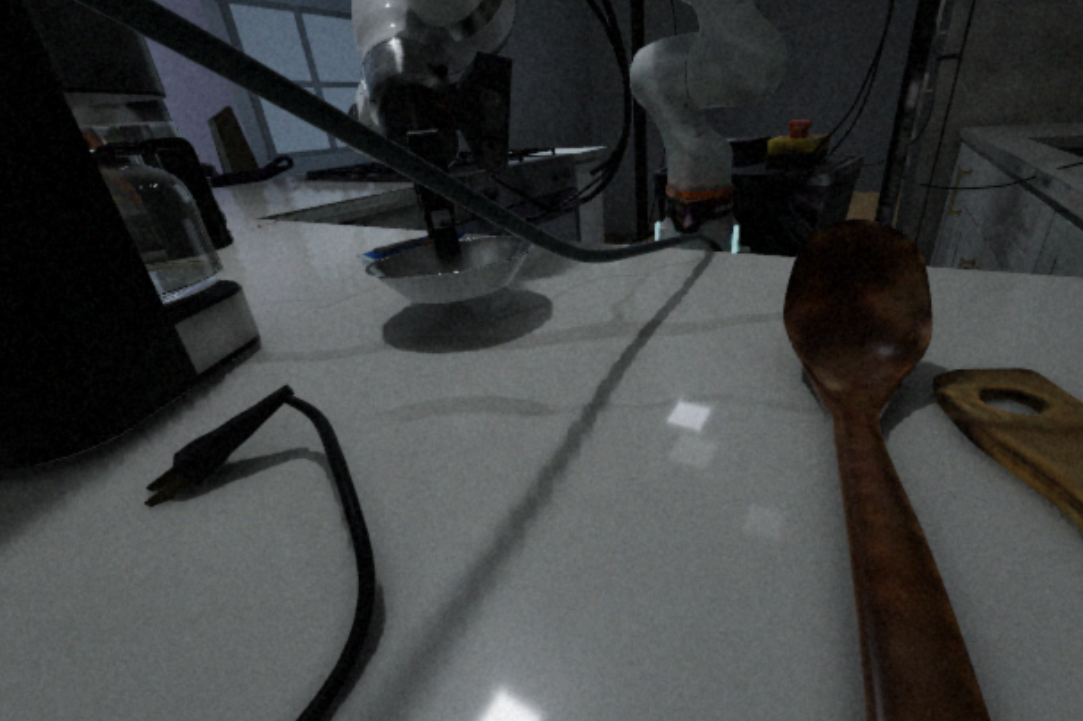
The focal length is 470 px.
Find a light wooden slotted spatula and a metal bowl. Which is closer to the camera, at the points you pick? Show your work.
Light wooden slotted spatula: pixel (1071, 436), depth ≈ 19.8 cm
Metal bowl: pixel (425, 281), depth ≈ 33.0 cm
Compare the depths: 19.8 < 33.0
Closer to the camera: light wooden slotted spatula
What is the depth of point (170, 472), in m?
0.22
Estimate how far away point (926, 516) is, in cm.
17.6
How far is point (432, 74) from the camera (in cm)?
47.0
